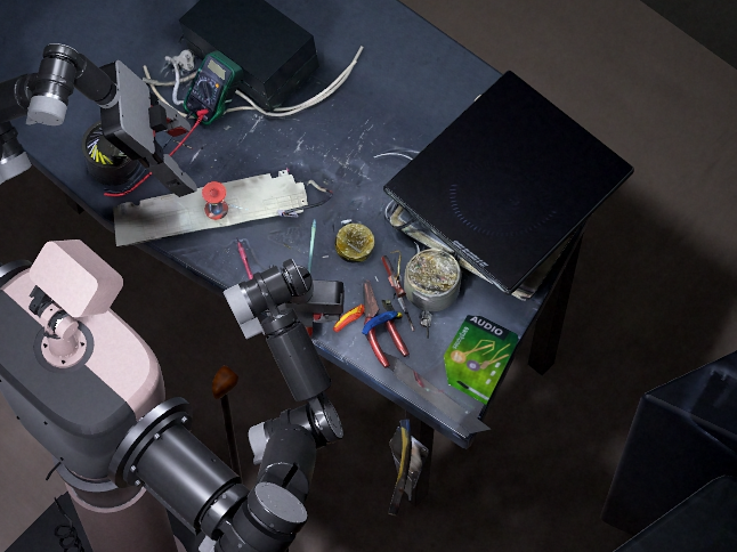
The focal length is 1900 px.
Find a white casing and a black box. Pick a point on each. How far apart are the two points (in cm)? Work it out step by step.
White casing: pixel (163, 214), depth: about 353.8 cm
Black box: pixel (268, 72), depth: about 353.9 cm
Offset across the image: about 33.0 cm
Depth offset = 353.9 - 353.8 = 0.1 cm
Distance = sqrt(offset across the image^2 + depth offset^2) = sqrt(33.0^2 + 0.1^2) = 33.0 cm
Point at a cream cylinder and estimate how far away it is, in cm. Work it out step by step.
Location: (423, 273)
Opposite edges: (432, 248), (432, 311)
Size in pixels = 311 - 248 = 63 px
Actual size: about 11.4 cm
Distance from the camera = focal length * actual size / size in pixels = 1900 * 11.4 / 63 = 343.8 cm
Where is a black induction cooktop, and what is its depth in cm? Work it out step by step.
Location: (526, 179)
Opposite edges: (451, 122), (567, 238)
Size in pixels = sqrt((567 - 451)^2 + (238 - 122)^2) = 164 px
Actual size: about 30.9 cm
Distance from the camera = focal length * actual size / size in pixels = 1900 * 30.9 / 164 = 358.0 cm
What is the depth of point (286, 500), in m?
2.815
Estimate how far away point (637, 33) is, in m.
4.726
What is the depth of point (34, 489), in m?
4.236
